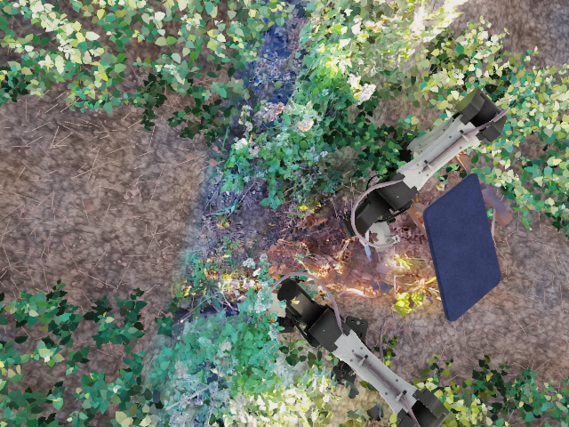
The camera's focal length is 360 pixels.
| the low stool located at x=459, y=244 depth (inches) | 36.1 |
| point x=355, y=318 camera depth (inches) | 42.9 |
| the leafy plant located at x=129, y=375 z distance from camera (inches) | 33.4 |
